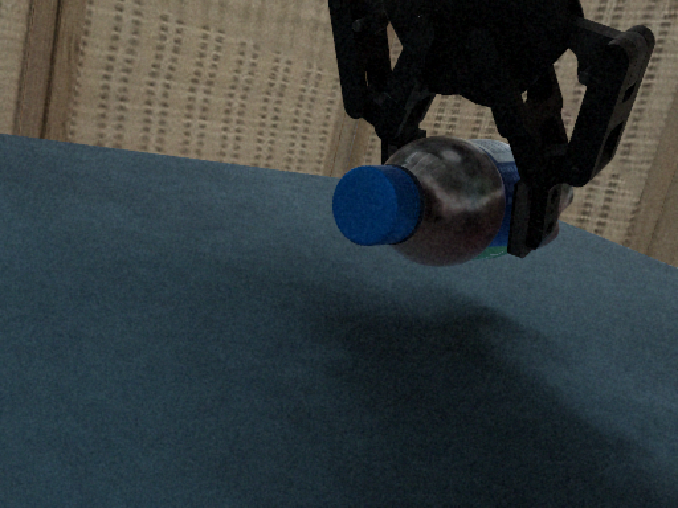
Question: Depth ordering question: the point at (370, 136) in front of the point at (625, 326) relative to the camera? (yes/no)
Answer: no

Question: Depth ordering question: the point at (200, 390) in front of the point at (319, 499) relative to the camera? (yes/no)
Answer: no

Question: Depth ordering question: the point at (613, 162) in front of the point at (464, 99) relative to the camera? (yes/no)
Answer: yes

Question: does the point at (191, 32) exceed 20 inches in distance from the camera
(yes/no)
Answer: yes

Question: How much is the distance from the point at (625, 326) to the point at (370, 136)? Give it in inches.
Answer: About 31.6 inches apart.

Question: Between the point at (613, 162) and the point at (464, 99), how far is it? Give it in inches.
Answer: It comes to 9.6 inches.

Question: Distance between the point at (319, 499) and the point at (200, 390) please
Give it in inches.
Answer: I get 2.5 inches.

